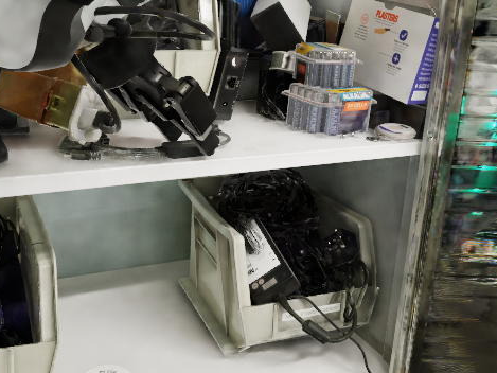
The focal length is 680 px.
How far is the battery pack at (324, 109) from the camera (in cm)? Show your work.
True size ~ 9.7 cm
Edges: (287, 108), (369, 112)
Size in pixels = sqrt((369 - 287)**2 + (112 - 108)**2) = 82 px
Distance from the camera = focal length * true size / size in pixels = 680 * 9.7 / 82 = 80.4 cm
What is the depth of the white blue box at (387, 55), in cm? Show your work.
True size ~ 9.9 cm
Edges: (377, 90), (401, 7)
Size in pixels = sqrt((401 - 377)**2 + (90 - 7)**2) = 86 px
Distance from the camera = focal length * true size / size in pixels = 680 * 9.9 / 86 = 78.3 cm
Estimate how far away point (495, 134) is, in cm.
75.8
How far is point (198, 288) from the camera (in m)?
1.062
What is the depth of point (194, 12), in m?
0.799
